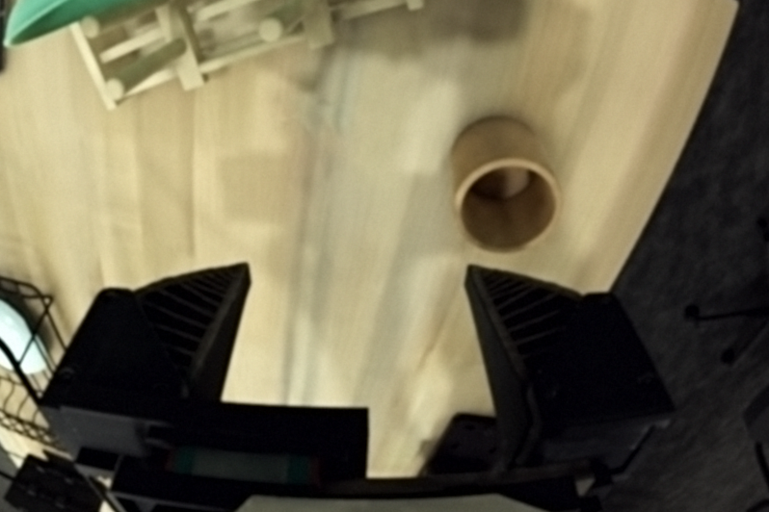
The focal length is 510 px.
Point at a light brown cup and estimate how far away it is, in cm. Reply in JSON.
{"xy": [495, 190], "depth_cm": 30.3}
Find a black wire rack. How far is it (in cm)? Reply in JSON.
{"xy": [23, 381], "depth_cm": 36.0}
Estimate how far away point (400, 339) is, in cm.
39.1
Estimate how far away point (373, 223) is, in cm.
33.6
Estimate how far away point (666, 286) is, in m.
1.353
